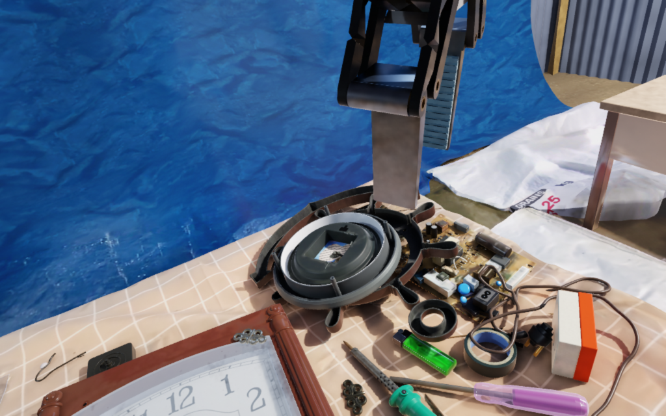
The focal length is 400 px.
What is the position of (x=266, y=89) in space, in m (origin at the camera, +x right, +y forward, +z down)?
(-0.285, 1.727, -0.508)

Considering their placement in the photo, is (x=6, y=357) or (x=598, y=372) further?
(x=6, y=357)

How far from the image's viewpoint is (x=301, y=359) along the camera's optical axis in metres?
0.466

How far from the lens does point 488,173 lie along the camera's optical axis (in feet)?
6.285

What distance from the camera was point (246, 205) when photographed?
60.22 inches

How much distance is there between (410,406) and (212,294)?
14.15 inches

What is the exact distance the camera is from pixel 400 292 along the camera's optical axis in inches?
21.58

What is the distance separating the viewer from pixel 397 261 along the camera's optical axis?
0.569 m

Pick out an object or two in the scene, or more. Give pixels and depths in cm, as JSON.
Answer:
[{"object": "green soldering iron", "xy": [409, 405], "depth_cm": 41.8}, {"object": "power cord", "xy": [542, 334], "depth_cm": 45.7}, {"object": "green lighter", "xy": [423, 354], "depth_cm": 48.0}, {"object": "purple screwdriver", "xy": [553, 399], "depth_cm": 40.1}, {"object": "tape roll", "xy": [509, 365], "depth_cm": 44.7}]

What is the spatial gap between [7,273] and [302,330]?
1.310 meters

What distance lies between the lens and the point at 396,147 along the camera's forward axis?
7.69 inches

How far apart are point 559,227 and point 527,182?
1.139ft

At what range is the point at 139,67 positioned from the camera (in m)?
1.502

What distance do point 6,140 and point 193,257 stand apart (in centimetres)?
75.1

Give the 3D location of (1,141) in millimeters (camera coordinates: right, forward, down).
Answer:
(-1140, 1388, -229)

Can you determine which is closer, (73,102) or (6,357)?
(6,357)

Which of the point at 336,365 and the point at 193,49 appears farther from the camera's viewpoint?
the point at 193,49

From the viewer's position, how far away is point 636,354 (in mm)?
445
